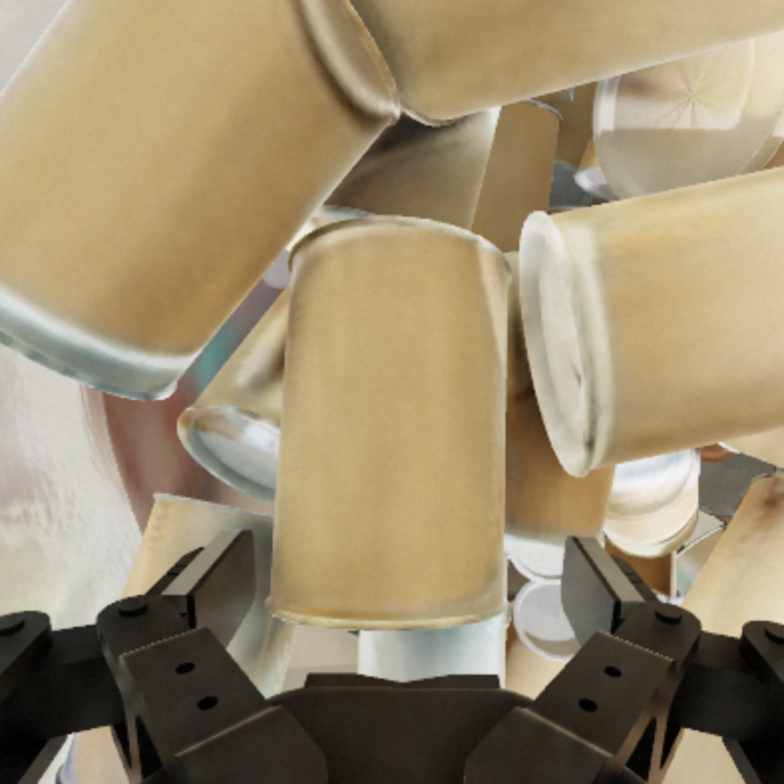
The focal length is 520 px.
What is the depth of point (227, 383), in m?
0.18
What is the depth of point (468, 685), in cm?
8.3
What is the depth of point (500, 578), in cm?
13.8
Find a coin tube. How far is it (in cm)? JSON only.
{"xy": [422, 363], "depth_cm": 12.5}
